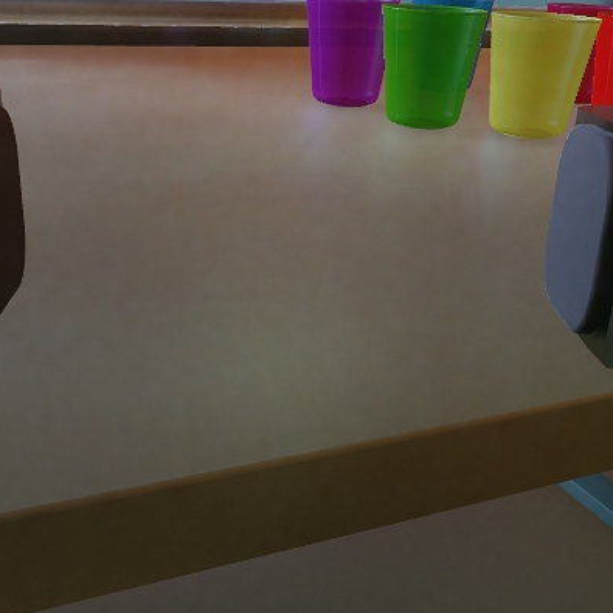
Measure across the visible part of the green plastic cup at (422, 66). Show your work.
Real size ≈ 6.4 cm
Edge pixels: (384, 64), (471, 69)
Apparent size = √((471 - 384)² + (69 - 64)²) = 87 px
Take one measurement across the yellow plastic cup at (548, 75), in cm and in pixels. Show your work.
Real size ≈ 6.5 cm
Edge pixels: (490, 74), (583, 76)
Apparent size = √((583 - 490)² + (76 - 74)²) = 93 px
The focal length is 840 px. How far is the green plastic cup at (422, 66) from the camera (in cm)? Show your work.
Distance = focal length · real size / apparent size = 840 · 6.4 / 87 = 61.8 cm
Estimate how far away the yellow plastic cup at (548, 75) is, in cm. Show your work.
Distance = focal length · real size / apparent size = 840 · 6.5 / 93 = 58.7 cm
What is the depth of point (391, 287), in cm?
33.4
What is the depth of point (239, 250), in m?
0.36
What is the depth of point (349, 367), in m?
0.27
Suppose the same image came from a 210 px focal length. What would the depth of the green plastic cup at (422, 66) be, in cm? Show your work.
Distance = focal length · real size / apparent size = 210 · 6.4 / 87 = 15.4 cm
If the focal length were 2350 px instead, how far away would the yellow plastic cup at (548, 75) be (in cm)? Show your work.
Distance = focal length · real size / apparent size = 2350 · 6.5 / 93 = 164.2 cm
